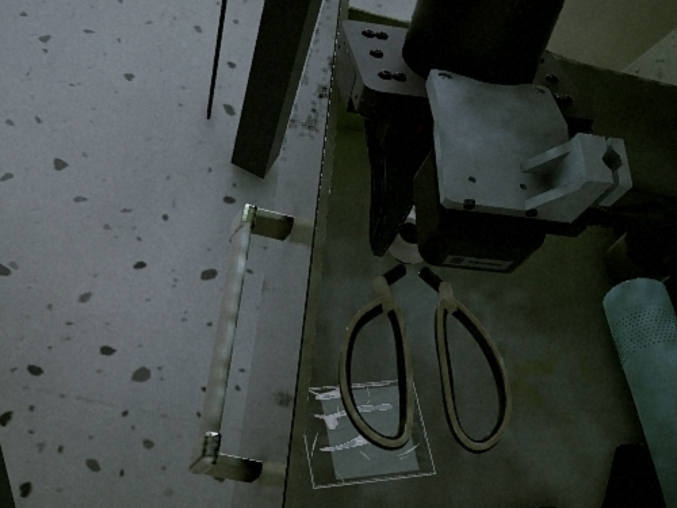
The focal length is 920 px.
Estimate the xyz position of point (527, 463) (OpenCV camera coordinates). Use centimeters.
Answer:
(9.9, 11.0, 49.0)

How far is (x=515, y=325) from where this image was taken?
0.534 m

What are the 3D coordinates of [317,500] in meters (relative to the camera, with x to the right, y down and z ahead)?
(-0.010, 0.121, 0.455)

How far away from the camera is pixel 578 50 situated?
125.6 cm

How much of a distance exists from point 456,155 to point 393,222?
3.71 inches

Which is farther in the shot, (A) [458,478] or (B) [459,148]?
(A) [458,478]

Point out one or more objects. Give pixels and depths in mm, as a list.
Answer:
- scissors (404,248): 440 mm

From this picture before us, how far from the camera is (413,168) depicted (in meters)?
0.386

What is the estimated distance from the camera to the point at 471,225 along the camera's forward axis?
33.0 cm

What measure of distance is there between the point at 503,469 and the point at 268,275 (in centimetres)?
16.9

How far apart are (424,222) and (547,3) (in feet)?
0.323

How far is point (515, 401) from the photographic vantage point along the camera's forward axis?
1.667 feet

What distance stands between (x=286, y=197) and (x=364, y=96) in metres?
0.166

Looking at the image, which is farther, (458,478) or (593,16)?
(593,16)

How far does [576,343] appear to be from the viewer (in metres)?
0.537

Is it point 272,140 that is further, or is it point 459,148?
point 272,140

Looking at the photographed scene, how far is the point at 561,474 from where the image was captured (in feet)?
1.612

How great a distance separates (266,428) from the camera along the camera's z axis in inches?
15.63
